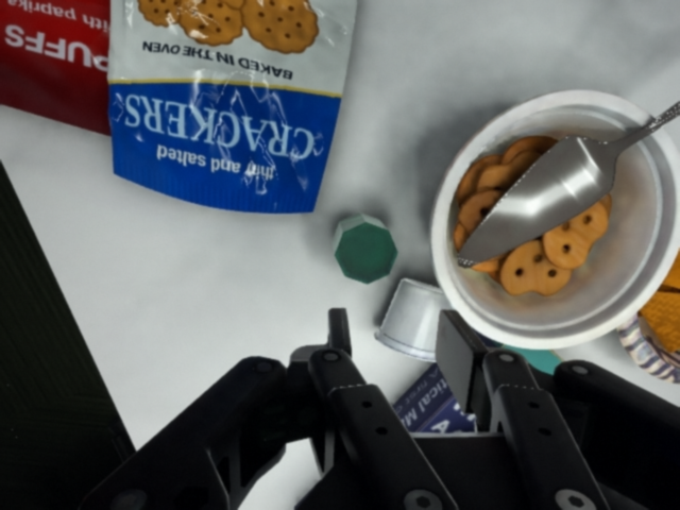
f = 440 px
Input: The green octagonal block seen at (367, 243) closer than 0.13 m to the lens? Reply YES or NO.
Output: NO.
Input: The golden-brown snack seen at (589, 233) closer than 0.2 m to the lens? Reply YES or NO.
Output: NO.
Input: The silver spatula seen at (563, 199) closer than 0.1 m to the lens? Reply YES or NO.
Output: NO.
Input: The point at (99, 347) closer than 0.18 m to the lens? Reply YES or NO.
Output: NO.
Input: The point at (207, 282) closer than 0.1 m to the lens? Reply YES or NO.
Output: NO.
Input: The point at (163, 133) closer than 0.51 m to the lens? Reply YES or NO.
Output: YES.
